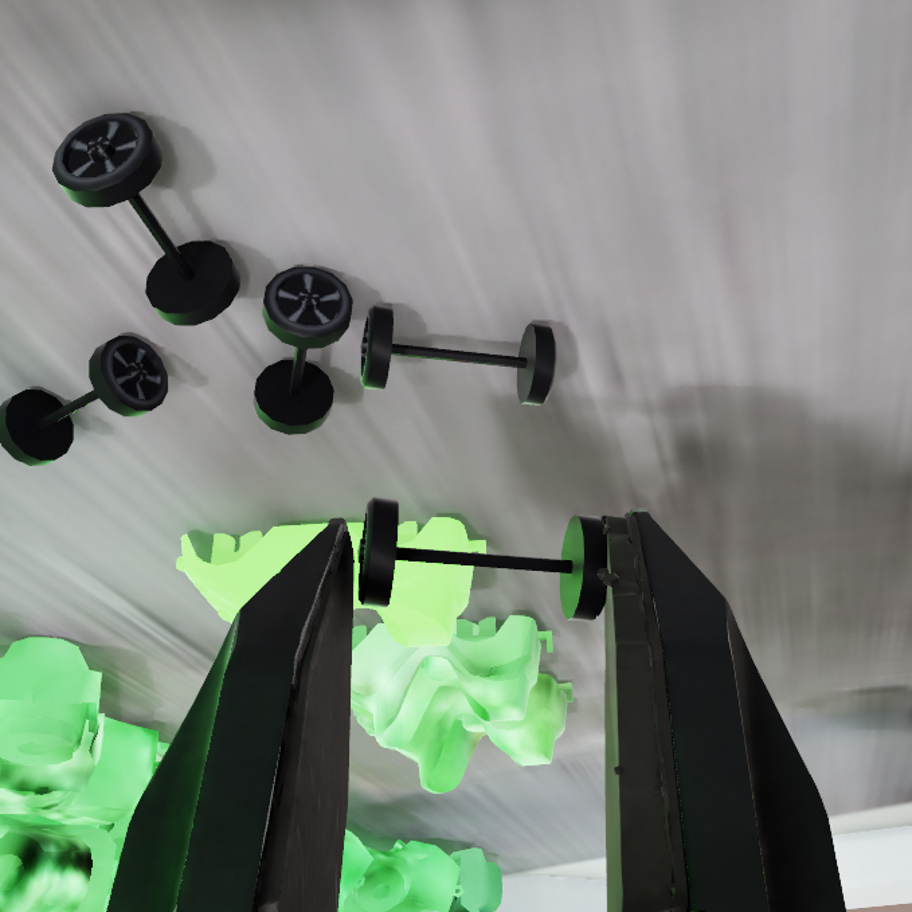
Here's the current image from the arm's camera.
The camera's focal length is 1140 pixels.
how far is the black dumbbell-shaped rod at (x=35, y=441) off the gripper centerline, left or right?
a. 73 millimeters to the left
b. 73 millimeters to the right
a
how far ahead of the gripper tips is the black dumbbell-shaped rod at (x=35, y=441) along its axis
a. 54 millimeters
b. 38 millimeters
b
